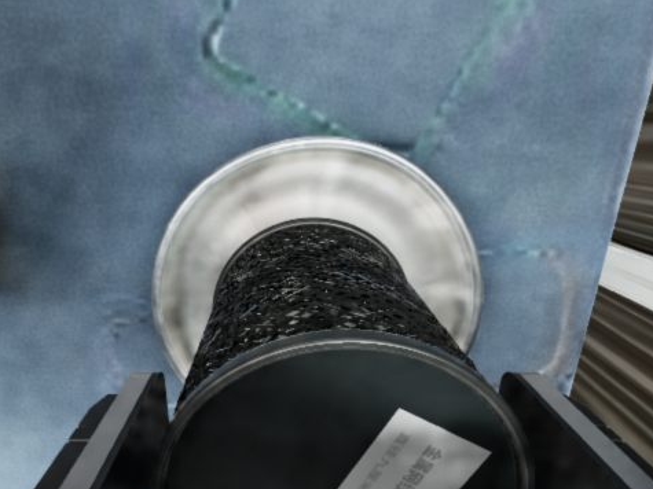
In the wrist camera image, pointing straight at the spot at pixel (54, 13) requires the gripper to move up.
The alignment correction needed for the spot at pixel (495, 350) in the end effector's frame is 8.7cm to the right and 3.3cm down.
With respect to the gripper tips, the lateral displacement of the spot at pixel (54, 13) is 9.8cm to the left.
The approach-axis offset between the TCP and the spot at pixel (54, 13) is 7.3cm.
